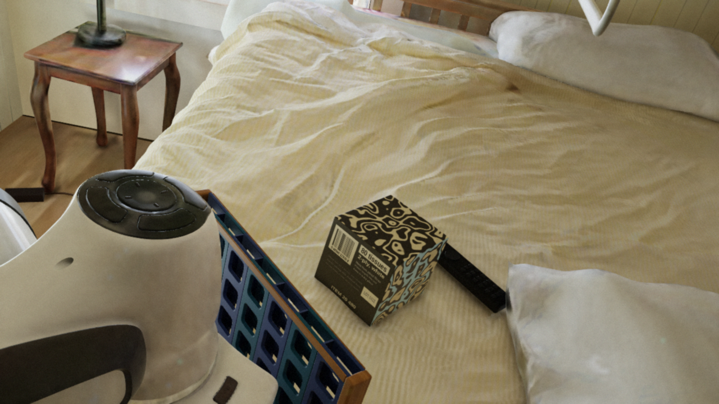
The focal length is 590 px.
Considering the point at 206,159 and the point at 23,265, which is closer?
the point at 23,265

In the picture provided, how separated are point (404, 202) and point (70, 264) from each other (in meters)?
0.771

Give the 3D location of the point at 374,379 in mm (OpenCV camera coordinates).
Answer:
(18, 218, 728)

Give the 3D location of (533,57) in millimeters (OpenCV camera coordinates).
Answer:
(516, -429, 1752)

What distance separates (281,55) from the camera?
4.813 ft

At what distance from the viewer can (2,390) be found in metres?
0.272

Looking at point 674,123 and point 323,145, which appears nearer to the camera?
point 323,145

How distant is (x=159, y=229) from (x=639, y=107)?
5.435 ft

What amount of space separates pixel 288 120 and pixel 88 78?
106.7cm

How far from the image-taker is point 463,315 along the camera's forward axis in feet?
2.867

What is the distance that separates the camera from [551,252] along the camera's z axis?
1035 mm

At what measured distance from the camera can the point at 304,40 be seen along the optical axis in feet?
5.058

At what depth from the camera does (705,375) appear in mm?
617

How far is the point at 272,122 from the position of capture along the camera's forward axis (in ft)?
3.867

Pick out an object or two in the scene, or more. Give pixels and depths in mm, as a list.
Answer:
- bedside lamp [97,30]: 2068 mm
- bedside table [129,59]: 1981 mm
- white pillow [673,53]: 1703 mm
- black remote [493,300]: 872 mm
- patterned black box [367,259]: 781 mm

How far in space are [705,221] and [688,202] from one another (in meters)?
0.061

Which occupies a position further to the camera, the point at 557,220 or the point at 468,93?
the point at 468,93

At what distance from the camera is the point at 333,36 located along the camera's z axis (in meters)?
1.599
